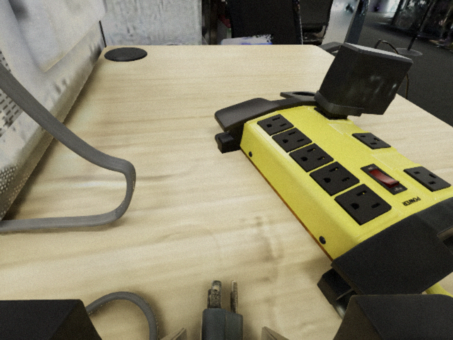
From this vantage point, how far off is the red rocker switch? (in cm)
Approx. 20.5 centimetres.

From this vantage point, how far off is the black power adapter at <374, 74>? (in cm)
Approx. 24.8 centimetres.

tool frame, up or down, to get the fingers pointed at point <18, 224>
Up.

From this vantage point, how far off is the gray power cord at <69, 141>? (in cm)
Approx. 14.9 centimetres.

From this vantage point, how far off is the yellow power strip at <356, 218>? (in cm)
Approx. 17.1 centimetres.

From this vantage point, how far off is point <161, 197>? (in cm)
Approx. 23.3 centimetres.

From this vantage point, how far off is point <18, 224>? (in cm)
Approx. 18.3 centimetres.

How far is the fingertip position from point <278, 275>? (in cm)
Approx. 5.8 centimetres.

